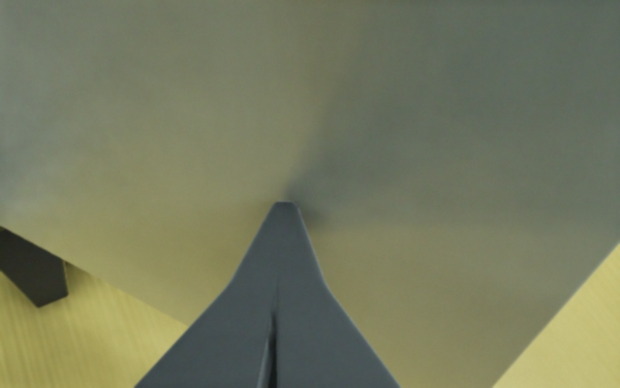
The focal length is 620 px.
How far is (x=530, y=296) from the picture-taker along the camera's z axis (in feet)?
0.362

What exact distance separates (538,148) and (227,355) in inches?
1.91

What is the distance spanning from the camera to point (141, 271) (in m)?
0.220

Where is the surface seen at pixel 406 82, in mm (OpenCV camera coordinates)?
(13, -15, 85)

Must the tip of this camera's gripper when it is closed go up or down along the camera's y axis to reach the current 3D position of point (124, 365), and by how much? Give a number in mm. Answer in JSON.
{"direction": "down", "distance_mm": 92}

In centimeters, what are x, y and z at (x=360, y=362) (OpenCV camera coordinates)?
(0.6, 2.1, 7.8)

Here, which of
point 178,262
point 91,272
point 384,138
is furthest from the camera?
point 91,272

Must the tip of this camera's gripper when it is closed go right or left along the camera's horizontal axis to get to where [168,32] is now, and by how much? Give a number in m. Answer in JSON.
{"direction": "left", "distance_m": 0.018}

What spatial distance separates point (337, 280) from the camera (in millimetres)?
145

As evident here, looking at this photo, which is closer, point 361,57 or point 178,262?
point 361,57

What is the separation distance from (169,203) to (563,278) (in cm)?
9.7

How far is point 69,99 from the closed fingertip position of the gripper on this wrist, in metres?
0.057

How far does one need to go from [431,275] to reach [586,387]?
0.915ft

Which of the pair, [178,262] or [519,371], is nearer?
[178,262]

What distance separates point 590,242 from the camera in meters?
0.091

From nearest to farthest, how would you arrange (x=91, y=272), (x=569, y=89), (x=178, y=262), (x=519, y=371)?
(x=569, y=89) → (x=178, y=262) → (x=91, y=272) → (x=519, y=371)

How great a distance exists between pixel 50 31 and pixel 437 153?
79 millimetres

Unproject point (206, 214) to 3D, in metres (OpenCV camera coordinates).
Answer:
(-0.025, 0.005, 0.153)

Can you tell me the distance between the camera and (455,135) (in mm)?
88

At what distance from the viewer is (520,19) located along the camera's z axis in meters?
0.068

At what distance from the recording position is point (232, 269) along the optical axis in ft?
0.570

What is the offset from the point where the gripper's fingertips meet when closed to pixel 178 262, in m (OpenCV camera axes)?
(-0.035, 0.015, 0.061)

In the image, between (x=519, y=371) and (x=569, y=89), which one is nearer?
(x=569, y=89)

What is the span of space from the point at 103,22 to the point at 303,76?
0.041 m

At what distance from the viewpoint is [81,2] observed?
0.108 metres

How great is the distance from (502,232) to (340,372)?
0.040 meters

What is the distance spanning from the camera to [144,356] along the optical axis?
359 millimetres
